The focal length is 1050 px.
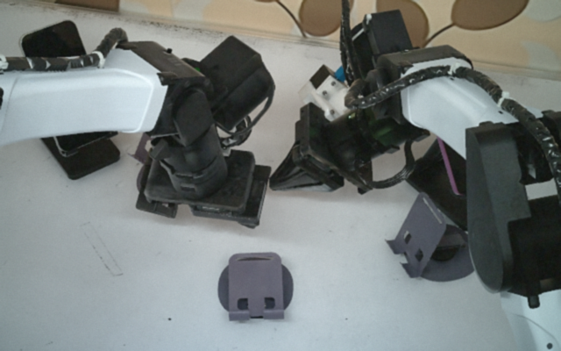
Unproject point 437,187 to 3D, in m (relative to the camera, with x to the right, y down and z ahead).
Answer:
(0.188, 0.014, 1.261)

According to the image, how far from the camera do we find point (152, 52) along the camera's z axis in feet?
2.985

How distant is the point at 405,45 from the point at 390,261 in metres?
0.267

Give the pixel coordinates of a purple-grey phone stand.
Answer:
(256,293)

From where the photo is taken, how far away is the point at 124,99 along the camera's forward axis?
85.1cm

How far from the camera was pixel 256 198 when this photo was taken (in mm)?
1061

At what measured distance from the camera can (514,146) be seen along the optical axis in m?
0.779

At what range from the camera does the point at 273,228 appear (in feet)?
4.021

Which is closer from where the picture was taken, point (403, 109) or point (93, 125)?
point (93, 125)

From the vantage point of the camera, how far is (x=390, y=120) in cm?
105.0

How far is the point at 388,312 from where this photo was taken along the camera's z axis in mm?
1145

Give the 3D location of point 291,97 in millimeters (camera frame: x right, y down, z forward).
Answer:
(14, -101, 1380)

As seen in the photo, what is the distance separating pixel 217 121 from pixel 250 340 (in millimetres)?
253

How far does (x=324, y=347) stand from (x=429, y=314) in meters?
0.123

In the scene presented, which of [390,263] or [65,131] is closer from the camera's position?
[65,131]

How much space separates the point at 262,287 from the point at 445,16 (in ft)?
1.640

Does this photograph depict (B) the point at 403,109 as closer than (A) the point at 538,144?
No

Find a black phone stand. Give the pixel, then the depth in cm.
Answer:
[80,166], 127.8 cm

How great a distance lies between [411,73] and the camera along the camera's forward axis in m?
0.924
